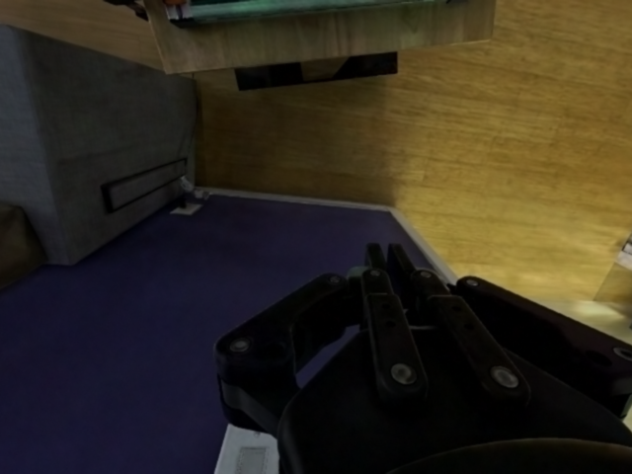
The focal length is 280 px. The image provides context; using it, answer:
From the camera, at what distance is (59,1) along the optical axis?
1.126 m

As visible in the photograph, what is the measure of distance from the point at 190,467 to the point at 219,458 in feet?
0.104

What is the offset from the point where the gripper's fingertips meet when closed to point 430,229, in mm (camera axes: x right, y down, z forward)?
(594, -55, 1324)

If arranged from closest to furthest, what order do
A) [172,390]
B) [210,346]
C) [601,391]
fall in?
[601,391] → [172,390] → [210,346]

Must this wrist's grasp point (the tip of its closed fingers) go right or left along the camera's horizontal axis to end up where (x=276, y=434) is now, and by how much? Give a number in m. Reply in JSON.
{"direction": "left", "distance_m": 0.051}

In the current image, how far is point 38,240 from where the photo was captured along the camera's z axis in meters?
0.649

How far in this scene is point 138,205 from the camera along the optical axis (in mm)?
923

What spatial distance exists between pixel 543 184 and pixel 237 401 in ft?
5.995

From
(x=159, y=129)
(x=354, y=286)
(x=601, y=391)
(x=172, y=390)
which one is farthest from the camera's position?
(x=159, y=129)

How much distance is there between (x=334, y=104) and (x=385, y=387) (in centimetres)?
134.8

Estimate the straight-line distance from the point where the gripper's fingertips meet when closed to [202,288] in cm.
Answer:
57.2

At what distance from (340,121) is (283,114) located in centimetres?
25.8

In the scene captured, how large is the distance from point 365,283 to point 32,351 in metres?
0.597

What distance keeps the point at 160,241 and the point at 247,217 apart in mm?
323

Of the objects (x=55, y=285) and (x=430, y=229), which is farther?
(x=430, y=229)

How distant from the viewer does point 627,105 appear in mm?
1233

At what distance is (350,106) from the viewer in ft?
4.109

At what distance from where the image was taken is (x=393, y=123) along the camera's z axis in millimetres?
1279

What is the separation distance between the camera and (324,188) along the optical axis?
55.17 inches

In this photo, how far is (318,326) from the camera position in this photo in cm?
12.3

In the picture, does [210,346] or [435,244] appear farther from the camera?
[435,244]

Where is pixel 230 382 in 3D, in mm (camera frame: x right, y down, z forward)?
(-23, 41, 79)

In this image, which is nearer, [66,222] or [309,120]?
[66,222]

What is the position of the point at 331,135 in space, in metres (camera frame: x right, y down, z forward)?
(0.077, -0.477, 1.303)

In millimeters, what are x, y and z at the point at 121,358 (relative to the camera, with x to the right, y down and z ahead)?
(-302, 191, 460)

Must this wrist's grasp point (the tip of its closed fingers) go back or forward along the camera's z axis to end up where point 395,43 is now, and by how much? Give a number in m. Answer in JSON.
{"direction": "forward", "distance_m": 0.338}

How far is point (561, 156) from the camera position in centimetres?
133.0
